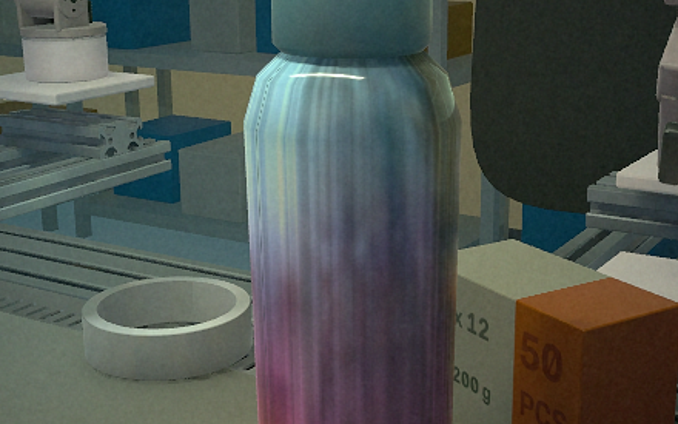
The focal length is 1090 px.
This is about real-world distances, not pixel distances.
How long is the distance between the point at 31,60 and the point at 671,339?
774 millimetres

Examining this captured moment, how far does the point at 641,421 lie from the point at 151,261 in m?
0.394

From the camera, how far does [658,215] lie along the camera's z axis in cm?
75.9

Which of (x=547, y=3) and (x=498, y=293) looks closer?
(x=498, y=293)

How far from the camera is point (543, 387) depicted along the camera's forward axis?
42.3cm

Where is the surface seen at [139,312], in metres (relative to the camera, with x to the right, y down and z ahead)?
(-0.110, 0.055, 0.600)

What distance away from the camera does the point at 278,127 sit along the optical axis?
1.143 ft

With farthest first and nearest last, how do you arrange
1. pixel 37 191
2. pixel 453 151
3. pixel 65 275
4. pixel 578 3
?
pixel 578 3 → pixel 37 191 → pixel 65 275 → pixel 453 151

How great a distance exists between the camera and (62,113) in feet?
3.613

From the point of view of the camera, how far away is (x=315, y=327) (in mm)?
359

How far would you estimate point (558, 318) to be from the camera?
0.410 metres

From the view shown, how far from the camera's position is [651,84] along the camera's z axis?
4.929 ft

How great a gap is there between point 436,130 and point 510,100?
126.3 centimetres

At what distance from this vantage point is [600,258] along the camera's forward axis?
0.719 m

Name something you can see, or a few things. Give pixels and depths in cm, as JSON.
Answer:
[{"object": "small carton", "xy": [606, 387], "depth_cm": 41.1}]

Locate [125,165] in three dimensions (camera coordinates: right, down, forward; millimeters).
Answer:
(-208, -45, 1064)

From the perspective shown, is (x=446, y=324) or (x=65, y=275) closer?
(x=446, y=324)

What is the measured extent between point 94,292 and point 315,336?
0.330 meters
